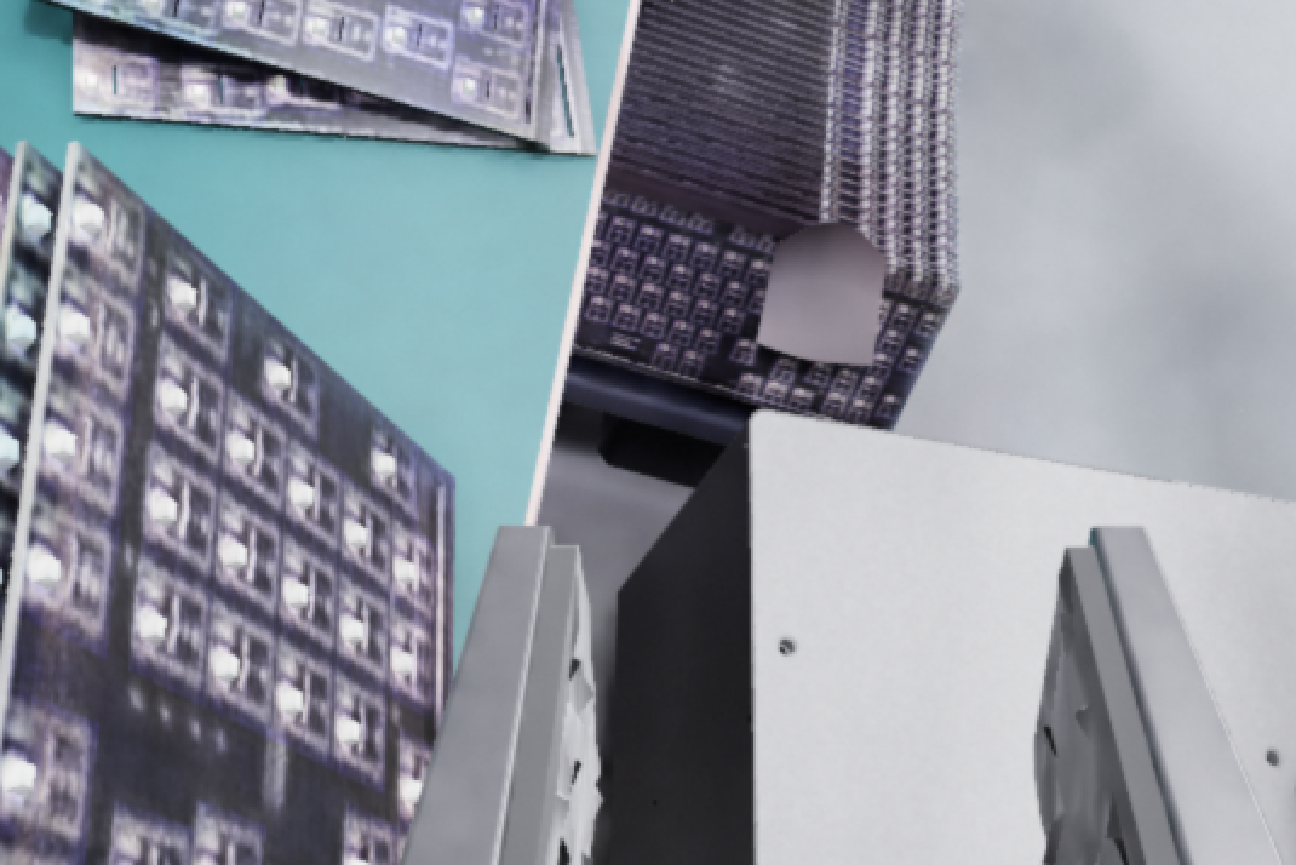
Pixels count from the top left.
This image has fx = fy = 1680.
Before I do anything, I need to know how wide the paper slip @ column 841, row 291 is. Answer: About 7.7 centimetres.
How far does the paper slip @ column 841, row 291 lie from the point of view of this shot? Answer: About 108.9 centimetres.
